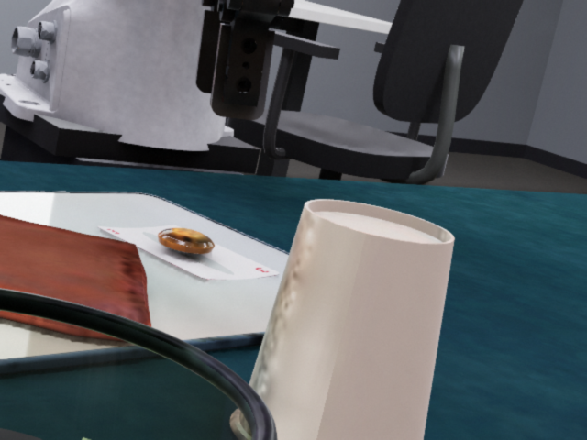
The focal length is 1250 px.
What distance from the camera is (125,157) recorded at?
915 millimetres

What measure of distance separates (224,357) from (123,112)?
16.31 inches

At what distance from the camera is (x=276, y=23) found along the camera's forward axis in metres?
0.505

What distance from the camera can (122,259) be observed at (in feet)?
1.886

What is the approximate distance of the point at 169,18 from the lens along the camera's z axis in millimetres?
908

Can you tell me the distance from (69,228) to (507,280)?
0.287 m

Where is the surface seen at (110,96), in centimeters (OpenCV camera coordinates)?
(-13.3, -9.0, 90.9)

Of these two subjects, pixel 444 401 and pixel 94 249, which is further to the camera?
pixel 94 249

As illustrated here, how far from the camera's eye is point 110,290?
0.524m

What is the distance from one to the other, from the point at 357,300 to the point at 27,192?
0.355 metres

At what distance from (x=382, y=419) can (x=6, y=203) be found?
332 millimetres

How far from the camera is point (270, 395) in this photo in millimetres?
432

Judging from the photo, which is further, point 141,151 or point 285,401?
point 141,151

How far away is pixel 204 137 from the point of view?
946 millimetres

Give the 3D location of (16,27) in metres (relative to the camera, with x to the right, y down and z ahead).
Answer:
(-0.215, -0.150, 0.976)

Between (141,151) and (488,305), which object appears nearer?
(488,305)

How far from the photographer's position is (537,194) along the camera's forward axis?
1.185 meters

